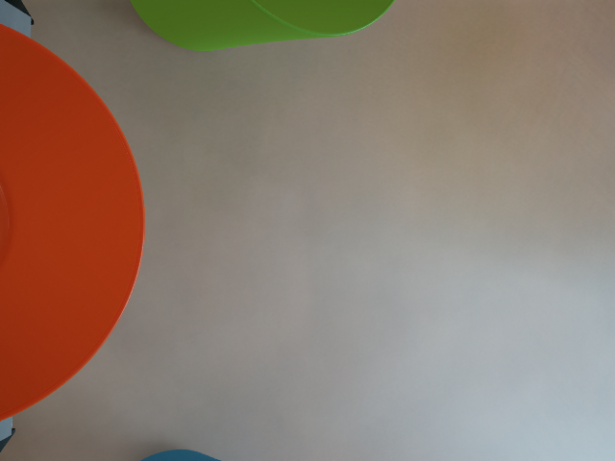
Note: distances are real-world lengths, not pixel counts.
- What's the as-the-crow-flies distance from the spot at pixel (29, 24) to the spot at pixel (8, 12)?
- 0.8 centimeters
- Please determine how far apart the spot at pixel (6, 422) and the spot at pixel (19, 3) are.
- 8.9 centimeters
- What's the camera depth reading for the spot at pixel (6, 422)?
- 14.6 centimeters
- How far off is the spot at pixel (3, 436) from whoever took this picture?
- 14.5 centimeters
- Depth estimate for the spot at pixel (0, 1), please.
- 13.7 centimeters
